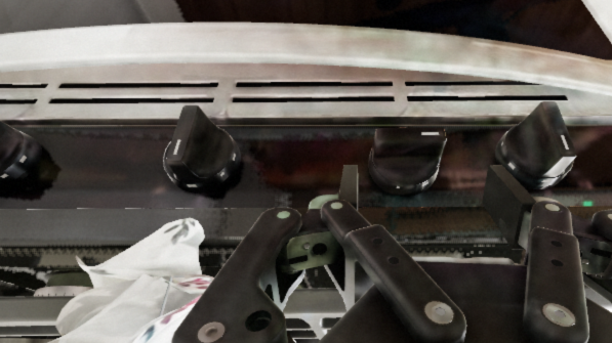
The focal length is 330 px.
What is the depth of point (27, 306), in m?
0.200
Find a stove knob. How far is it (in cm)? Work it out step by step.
Position in the image: (392, 165)
Opposite edges: (368, 160), (439, 162)
Span in the image = √((439 - 368)² + (162 - 160)²) = 71 px
Actual span ≈ 5.1 cm
Distance from the camera = focal length · actual span / span in the image = 330 · 5.1 / 71 = 23.7 cm
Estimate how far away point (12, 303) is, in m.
0.198
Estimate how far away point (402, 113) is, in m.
0.281
